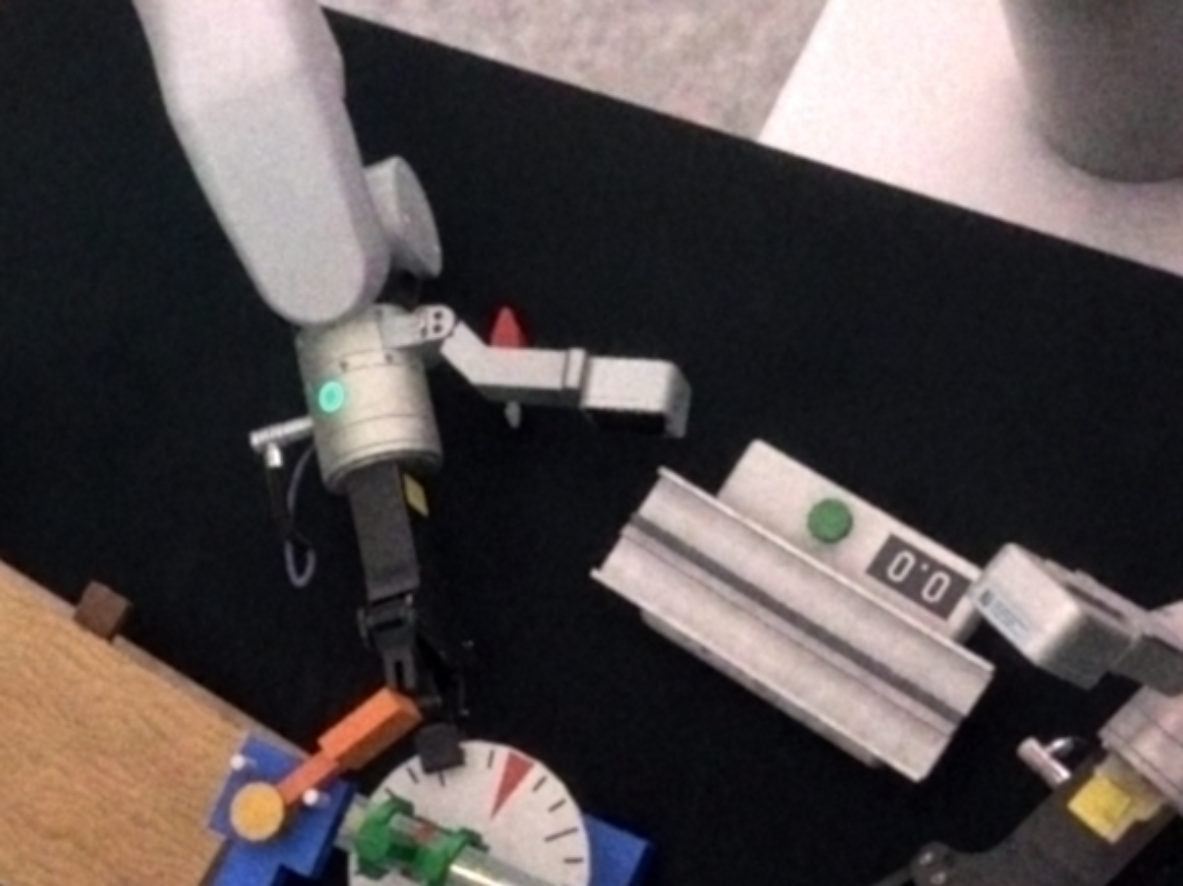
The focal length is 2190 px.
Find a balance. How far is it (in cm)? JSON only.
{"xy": [812, 604], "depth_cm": 99.6}
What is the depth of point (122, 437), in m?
1.176
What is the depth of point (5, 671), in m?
1.091
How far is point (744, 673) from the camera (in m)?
1.012
